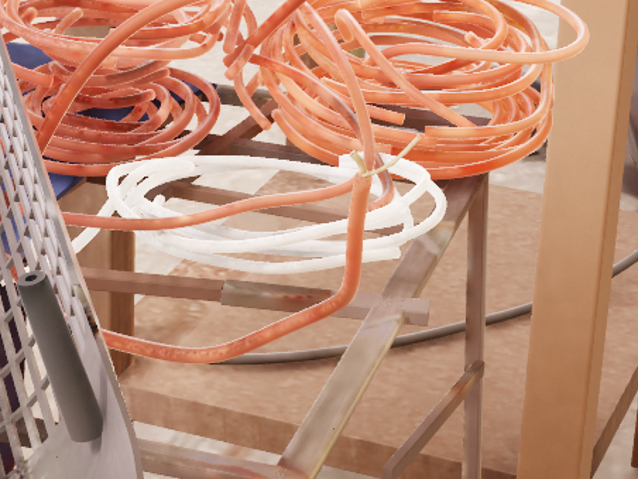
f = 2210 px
How do the surface at (229,45) and the surface at (572,392) compare, which is closer to the camera?
the surface at (229,45)
the depth at the white cable coil at (335,257)?
roughly 81.3 cm
What's the length of the vector from the white cable coil at (335,257) to the surface at (350,452)?
roughly 56.1 cm
Straight-line distance, the surface at (572,392) to the surface at (62,401)?
roughly 69.7 cm
